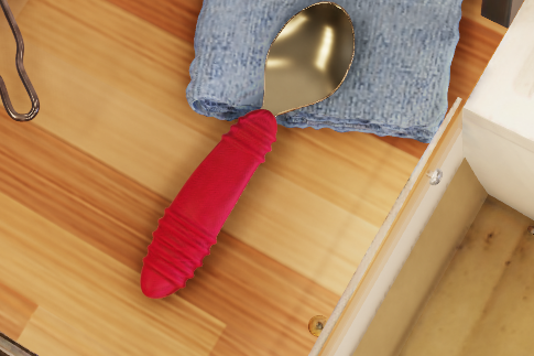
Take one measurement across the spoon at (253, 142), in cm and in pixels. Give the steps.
True size ≈ 13.2 cm
Edge pixels: (150, 297), (343, 8)
Apparent size = sqrt((343 - 150)^2 + (297 - 8)^2) = 348 px
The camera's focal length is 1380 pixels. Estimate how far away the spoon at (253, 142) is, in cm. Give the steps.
Depth = focal length * true size / apparent size = 1380 * 13.2 / 348 = 52.3 cm
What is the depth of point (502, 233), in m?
0.607
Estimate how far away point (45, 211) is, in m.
0.544
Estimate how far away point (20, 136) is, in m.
0.557
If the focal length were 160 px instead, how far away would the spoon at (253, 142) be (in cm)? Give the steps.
Depth = focal length * true size / apparent size = 160 * 13.2 / 348 = 6.1 cm
